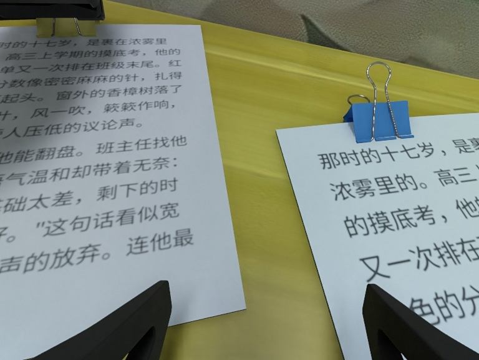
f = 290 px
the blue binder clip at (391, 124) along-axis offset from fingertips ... 14.5 centimeters.
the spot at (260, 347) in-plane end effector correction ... Left: 0.5 centimeters and down: 4.5 centimeters.
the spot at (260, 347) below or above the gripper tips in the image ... Below.
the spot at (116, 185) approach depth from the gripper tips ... 8.6 centimeters.
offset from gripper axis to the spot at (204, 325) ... Left: 3.2 centimeters and down: 3.9 centimeters.
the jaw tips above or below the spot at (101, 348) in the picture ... Above.
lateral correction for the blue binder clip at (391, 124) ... Right.
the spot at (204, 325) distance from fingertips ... 5.4 centimeters.
